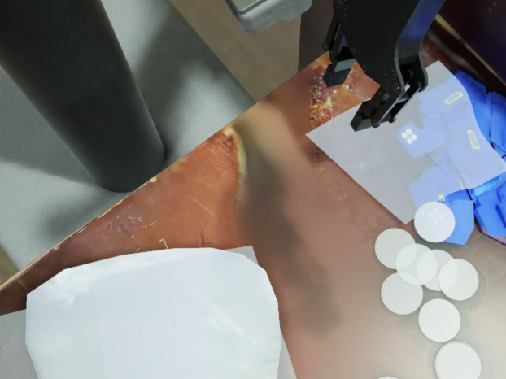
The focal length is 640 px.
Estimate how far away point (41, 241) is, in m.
1.009
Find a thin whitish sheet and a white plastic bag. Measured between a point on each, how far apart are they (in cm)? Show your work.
Thin whitish sheet: at (152, 372), depth ≈ 49.4 cm
White plastic bag: at (57, 335), depth ≈ 49.8 cm
Gap in the image plane ≈ 8.1 cm
Depth gap = 49.8 - 49.4 = 0.4 cm
Distance = √(gap in the image plane² + depth gap²) = √(8.1² + 0.4²) = 8.1 cm
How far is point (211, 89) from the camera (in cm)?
110.9
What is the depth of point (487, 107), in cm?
59.8
